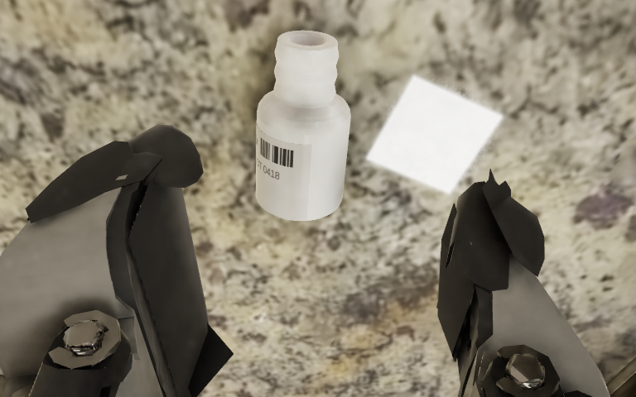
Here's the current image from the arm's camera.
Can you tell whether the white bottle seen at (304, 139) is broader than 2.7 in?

No.

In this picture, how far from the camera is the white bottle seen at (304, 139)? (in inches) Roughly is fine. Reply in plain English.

The z-distance from the camera to the white bottle seen at (304, 139) is 8 in.

